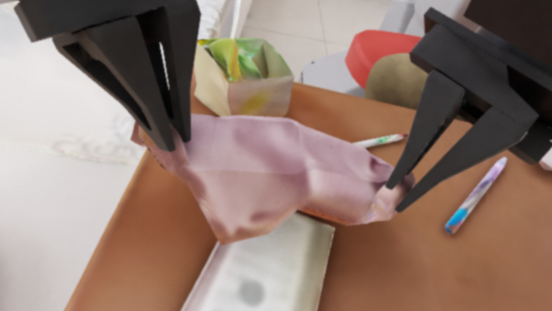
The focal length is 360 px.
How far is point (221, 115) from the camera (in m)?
0.35
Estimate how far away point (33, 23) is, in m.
0.13
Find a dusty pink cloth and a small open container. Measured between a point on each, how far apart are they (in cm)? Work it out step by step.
Dusty pink cloth: at (229, 156), depth: about 21.8 cm
Small open container: at (220, 78), depth: about 31.3 cm
Difference in the image plane: about 6.2 cm
Depth difference = 31.3 - 21.8 = 9.5 cm
Distance = sqrt(difference in the image plane^2 + depth difference^2) = sqrt(6.2^2 + 9.5^2) = 11.3 cm
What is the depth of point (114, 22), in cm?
14.9
